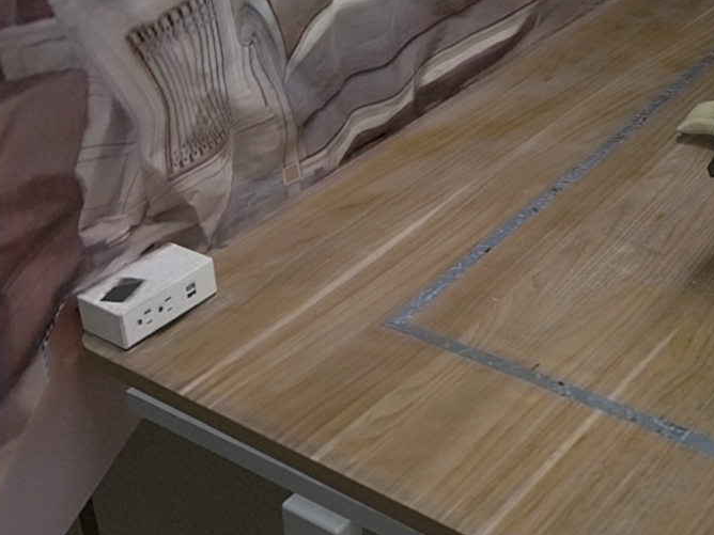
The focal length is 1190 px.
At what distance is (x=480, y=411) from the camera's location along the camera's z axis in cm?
113.0

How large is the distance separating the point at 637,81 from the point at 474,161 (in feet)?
1.164

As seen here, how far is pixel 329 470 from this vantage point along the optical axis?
1.070 metres

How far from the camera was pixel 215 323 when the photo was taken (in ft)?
4.187

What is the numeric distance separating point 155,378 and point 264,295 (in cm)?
18.2

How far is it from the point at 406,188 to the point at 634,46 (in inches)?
23.06

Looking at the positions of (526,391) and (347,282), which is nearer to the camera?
(526,391)

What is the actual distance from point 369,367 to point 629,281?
0.320m

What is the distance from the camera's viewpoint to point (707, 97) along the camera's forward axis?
5.651 feet

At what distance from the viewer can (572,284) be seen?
1315 mm

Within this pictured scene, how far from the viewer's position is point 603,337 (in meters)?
1.226

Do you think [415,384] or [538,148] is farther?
[538,148]

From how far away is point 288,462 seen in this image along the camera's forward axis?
1.106 meters

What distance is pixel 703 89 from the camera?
174.9 centimetres

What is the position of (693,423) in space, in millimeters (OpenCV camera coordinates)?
(307, 143, 1105)

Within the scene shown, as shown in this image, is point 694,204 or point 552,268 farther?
point 694,204

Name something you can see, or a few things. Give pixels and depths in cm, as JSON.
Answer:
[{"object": "yellow sponge", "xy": [708, 111], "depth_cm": 158.8}, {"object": "white power strip box", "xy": [136, 316], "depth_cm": 122.9}]

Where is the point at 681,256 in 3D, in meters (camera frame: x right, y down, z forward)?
(0.363, -0.012, 1.355)
